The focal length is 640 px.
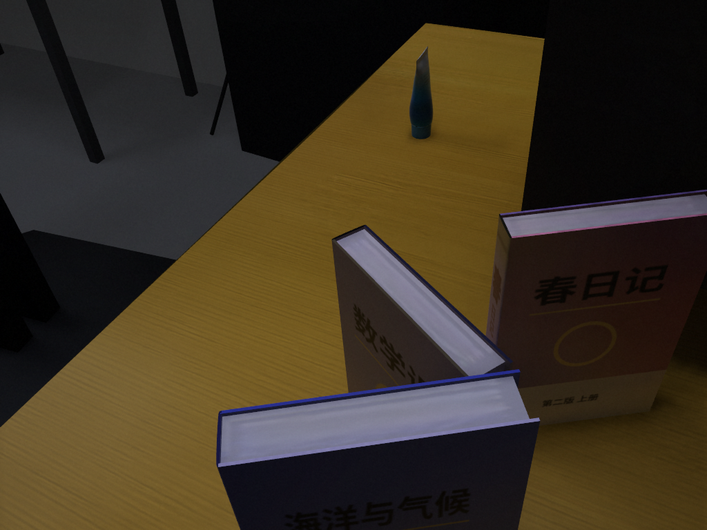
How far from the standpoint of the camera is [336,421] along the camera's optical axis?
33.7 centimetres

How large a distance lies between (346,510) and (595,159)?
0.35m

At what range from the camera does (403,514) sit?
37.1 centimetres

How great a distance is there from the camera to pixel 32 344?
1.43 metres

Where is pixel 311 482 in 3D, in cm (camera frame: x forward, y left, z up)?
(33.8, 2.2, -11.5)

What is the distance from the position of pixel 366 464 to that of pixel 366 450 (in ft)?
0.04

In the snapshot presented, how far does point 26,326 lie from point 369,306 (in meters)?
1.23

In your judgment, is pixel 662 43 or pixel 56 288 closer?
pixel 662 43

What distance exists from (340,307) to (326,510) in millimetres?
183

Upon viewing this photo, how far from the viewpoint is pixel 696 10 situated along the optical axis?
1.430 feet

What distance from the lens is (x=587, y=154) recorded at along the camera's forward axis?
53.6cm

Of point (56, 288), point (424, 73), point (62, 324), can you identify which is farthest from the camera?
point (56, 288)

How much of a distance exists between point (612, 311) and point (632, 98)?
0.548 ft

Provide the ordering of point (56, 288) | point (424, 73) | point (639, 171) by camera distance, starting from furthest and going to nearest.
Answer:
1. point (56, 288)
2. point (424, 73)
3. point (639, 171)

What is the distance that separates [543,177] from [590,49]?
121 mm

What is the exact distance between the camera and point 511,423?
1.071 ft

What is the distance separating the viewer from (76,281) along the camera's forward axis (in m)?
1.58

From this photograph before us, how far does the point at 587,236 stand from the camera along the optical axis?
0.46m

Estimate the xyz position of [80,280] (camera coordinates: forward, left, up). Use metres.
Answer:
(1.583, 0.675, -0.038)

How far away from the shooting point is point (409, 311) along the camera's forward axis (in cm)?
40.9

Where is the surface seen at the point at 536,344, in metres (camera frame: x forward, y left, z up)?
(0.530, -0.152, -0.065)

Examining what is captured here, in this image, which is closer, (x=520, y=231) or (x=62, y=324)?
(x=520, y=231)

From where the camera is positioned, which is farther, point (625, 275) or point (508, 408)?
point (625, 275)
